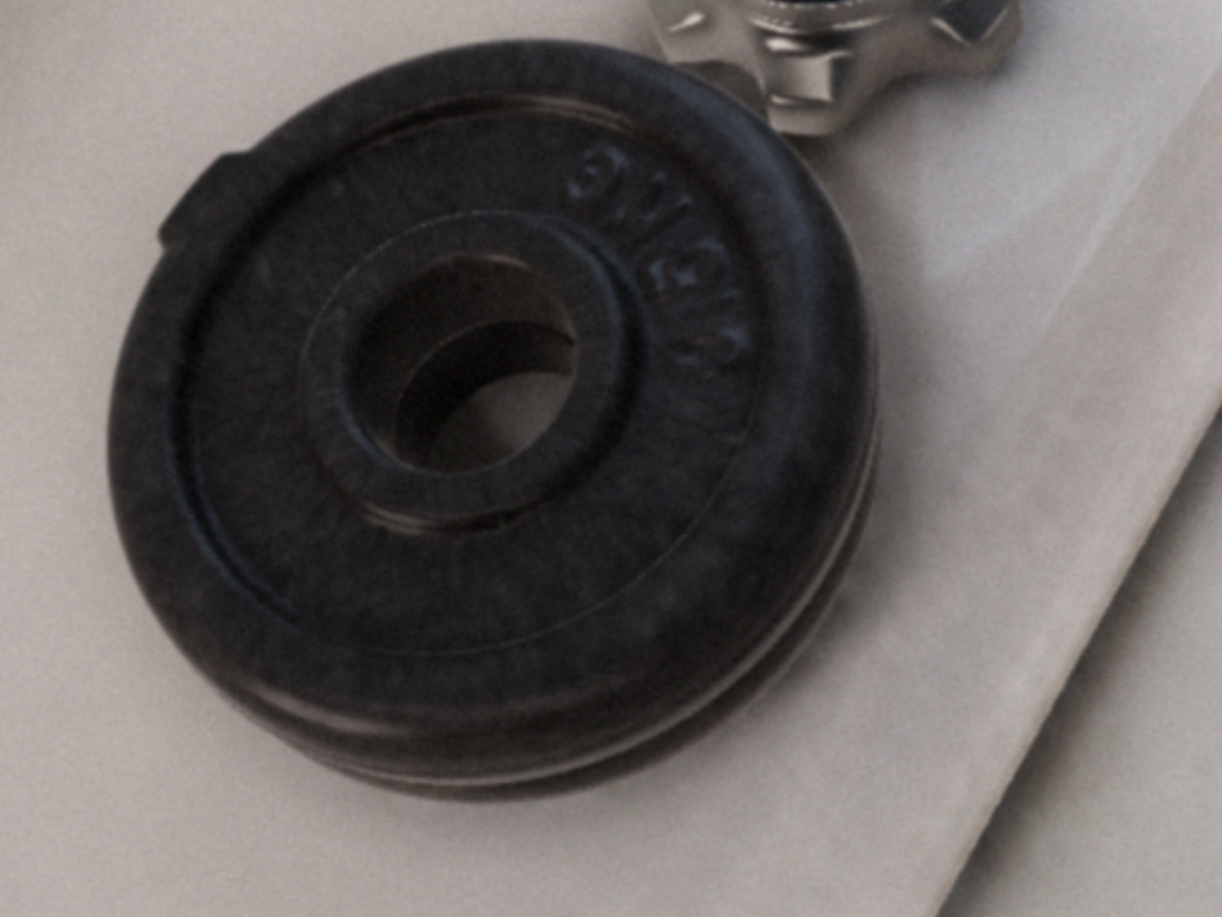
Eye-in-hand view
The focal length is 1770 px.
Give me the width of the black plate @ x=666, y=224, please. Answer in a sentence. -> Width-wise, the black plate @ x=666, y=224 comes in at 3.6 inches.
